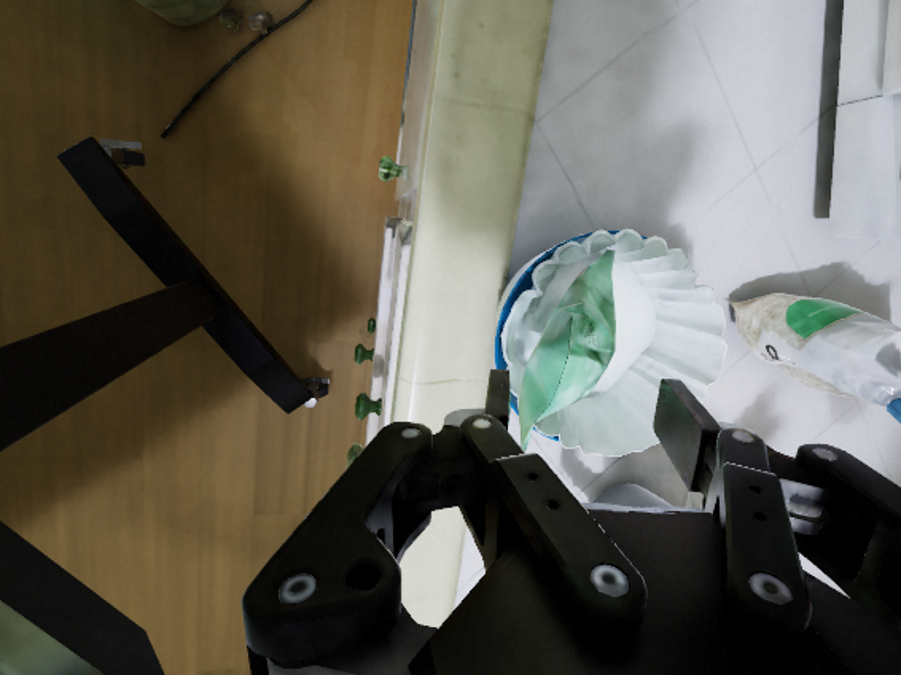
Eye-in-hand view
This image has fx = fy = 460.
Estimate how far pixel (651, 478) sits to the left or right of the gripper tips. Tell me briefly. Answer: Something like 3.2 inches to the right.
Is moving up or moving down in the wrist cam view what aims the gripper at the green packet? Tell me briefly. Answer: Up, in its own frame.
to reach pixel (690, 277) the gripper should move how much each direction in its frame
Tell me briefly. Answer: I'd say 2.7 inches to the right, 1.2 inches up and 3.0 inches forward.
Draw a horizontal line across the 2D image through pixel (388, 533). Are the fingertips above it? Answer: Yes.
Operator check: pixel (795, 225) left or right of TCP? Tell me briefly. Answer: Pixel (795, 225)? right.
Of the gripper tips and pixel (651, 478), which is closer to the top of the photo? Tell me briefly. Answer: The gripper tips are closer to the top edge than pixel (651, 478).
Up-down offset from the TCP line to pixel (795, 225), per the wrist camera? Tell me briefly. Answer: Target offset 1.9 inches up.
